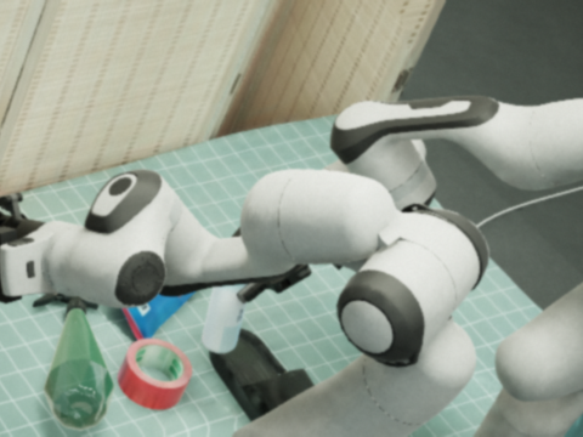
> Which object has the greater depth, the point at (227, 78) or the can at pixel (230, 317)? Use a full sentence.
When the point at (227, 78) and the can at pixel (230, 317) are compared by camera distance, the farther is the point at (227, 78).
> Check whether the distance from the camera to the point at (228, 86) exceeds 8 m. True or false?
false
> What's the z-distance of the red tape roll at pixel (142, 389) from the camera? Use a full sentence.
The photo places the red tape roll at pixel (142, 389) at a depth of 3.06 m.
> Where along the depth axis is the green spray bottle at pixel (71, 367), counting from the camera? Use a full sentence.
The green spray bottle at pixel (71, 367) lies at roughly 2.94 m from the camera.
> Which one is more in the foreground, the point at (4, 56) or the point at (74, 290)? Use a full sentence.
Depth-wise, of the point at (4, 56) and the point at (74, 290), the nearer is the point at (74, 290).
